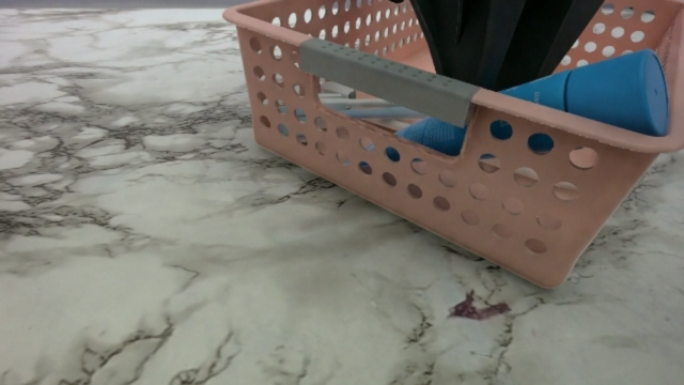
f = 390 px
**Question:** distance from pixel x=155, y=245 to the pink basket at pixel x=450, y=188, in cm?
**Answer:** About 14.2 cm

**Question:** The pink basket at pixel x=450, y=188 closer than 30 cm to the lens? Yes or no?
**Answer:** Yes

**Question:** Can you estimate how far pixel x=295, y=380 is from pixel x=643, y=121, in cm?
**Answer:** About 14.4 cm

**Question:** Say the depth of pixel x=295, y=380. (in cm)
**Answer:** About 14.0 cm

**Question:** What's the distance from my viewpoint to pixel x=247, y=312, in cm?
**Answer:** About 16.1 cm

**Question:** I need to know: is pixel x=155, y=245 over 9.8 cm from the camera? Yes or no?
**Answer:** Yes

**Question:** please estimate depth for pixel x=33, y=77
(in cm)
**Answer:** About 32.1 cm

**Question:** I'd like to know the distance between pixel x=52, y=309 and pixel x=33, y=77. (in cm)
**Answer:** About 25.7 cm

